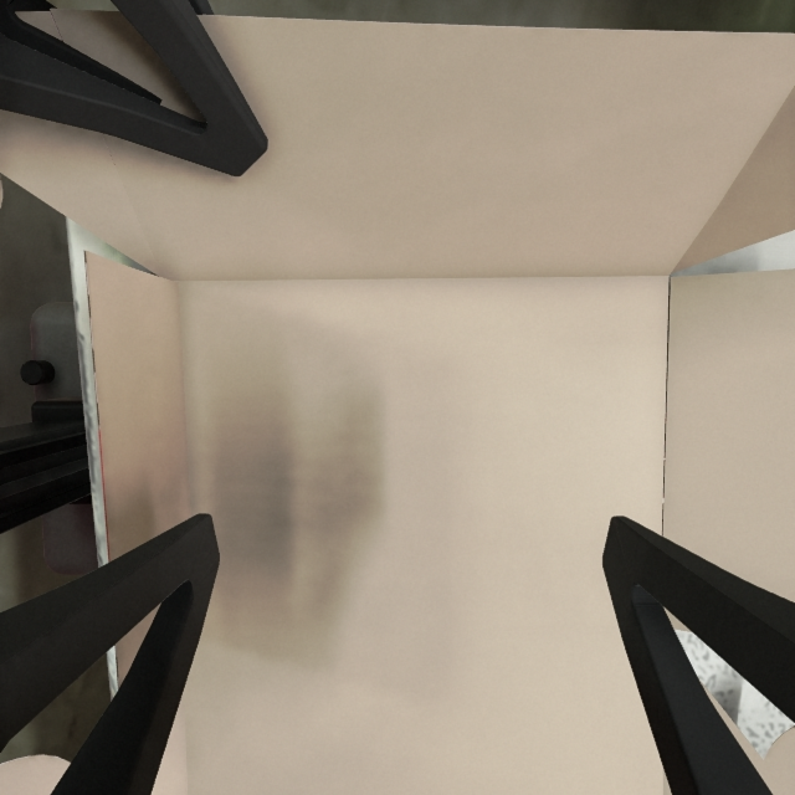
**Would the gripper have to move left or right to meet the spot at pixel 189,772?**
left

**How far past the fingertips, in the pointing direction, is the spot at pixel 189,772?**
1.7 centimeters

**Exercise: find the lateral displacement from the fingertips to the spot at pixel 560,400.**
5.5 centimeters right

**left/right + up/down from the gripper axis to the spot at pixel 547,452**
5.1 centimeters right and 2.1 centimeters down

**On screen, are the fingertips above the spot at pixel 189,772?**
yes

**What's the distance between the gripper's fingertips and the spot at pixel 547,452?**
8.8 centimeters

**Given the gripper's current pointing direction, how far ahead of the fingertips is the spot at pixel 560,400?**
7.6 centimeters

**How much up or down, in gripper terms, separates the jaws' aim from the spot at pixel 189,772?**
13.0 centimeters down

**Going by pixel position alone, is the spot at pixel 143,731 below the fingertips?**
yes

